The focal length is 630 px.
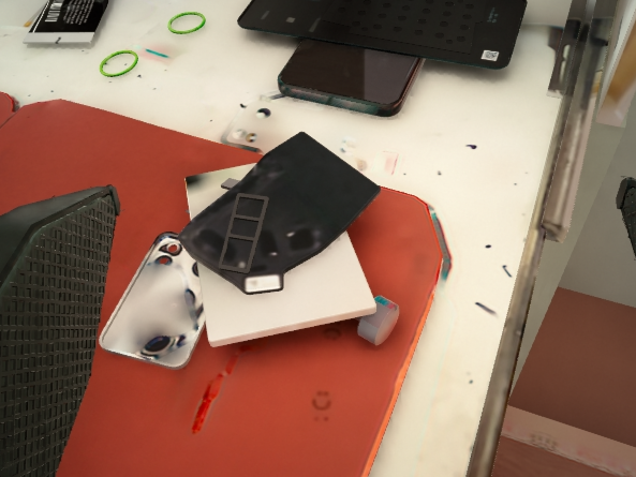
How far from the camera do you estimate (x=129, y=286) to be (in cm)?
27.1

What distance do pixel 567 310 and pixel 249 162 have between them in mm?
967

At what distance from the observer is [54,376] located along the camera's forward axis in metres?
0.080

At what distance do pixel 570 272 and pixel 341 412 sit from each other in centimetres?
99.8

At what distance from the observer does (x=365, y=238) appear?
11.19 inches

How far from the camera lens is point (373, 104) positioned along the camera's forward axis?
333 millimetres

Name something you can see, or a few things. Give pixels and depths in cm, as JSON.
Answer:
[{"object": "black smartphone", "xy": [350, 72], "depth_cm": 35.0}, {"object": "black flat sheet", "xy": [337, 196], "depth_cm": 26.6}, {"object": "black phone back panel", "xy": [455, 21], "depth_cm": 37.1}, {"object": "off-white rectangular slab", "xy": [336, 282], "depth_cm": 24.4}]

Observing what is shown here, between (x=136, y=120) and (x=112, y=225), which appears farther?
(x=136, y=120)

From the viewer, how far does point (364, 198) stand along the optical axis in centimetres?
26.4

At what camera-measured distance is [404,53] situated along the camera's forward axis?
35.4cm

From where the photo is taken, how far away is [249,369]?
0.247 m

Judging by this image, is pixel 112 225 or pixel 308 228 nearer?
pixel 112 225

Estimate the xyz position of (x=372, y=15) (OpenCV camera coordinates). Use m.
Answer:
(0.033, -0.134, 0.380)

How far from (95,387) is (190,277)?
0.195ft

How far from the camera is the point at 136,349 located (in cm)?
25.4

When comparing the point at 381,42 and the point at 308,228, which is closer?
the point at 308,228

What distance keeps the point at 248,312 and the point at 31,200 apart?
0.145 meters

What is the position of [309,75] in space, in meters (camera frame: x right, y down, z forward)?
(-0.005, -0.091, 0.350)
